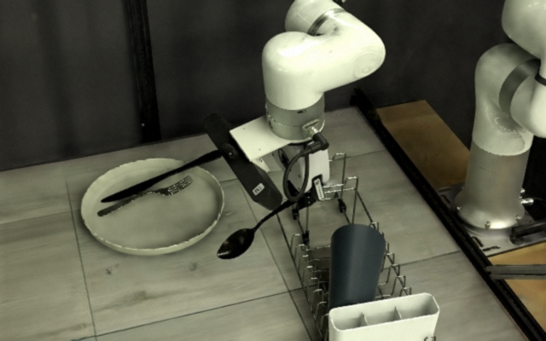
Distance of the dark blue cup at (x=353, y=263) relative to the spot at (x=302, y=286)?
0.10 meters
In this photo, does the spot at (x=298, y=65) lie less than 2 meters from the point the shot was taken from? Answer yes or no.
Yes
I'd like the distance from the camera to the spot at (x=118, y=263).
1.39 meters
